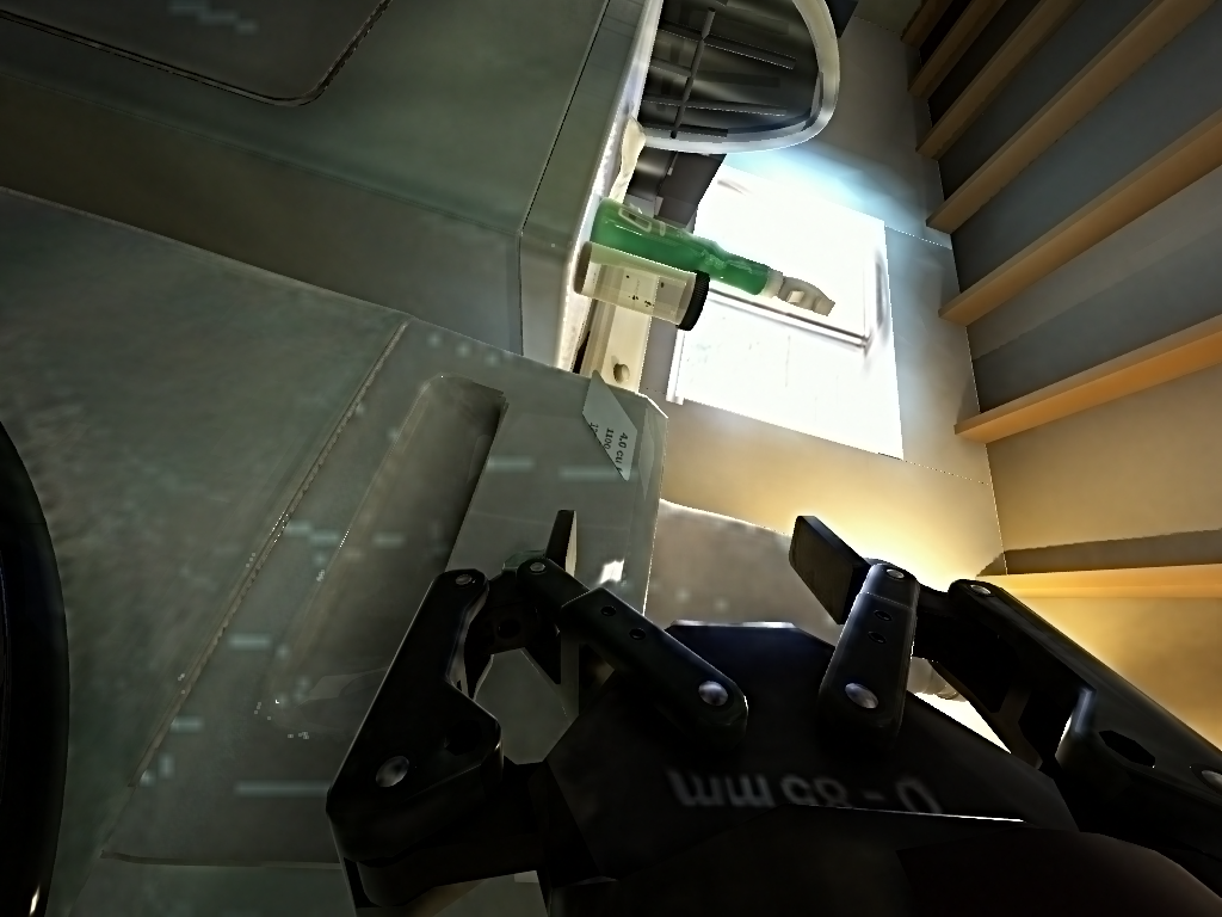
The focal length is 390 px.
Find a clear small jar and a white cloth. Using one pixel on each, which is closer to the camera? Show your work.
Clear small jar: at (600, 264), depth: about 31.2 cm
White cloth: at (633, 148), depth: about 47.4 cm
Comparison: 31.2 < 47.4
Closer to the camera: clear small jar
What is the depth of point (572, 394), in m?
0.222
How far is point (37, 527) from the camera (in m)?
0.132
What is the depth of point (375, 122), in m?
0.275
